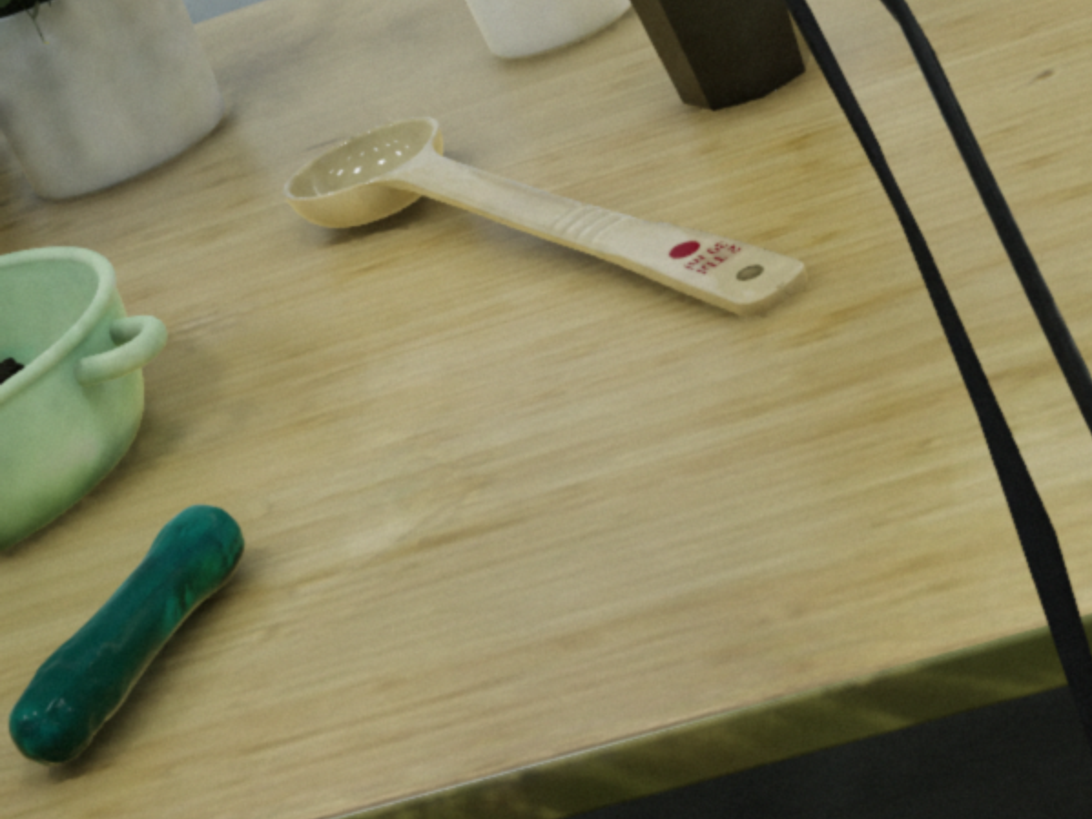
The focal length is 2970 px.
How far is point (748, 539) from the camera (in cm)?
81.5
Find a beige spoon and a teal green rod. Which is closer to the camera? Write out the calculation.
Beige spoon: pixel (356, 186), depth ~ 112.0 cm
Teal green rod: pixel (126, 630), depth ~ 85.8 cm
Compare the depths: 85.8 < 112.0
Answer: teal green rod
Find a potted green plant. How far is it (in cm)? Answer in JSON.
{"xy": [130, 79], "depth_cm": 129.2}
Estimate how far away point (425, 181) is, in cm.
109.8
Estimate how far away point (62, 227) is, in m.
1.28
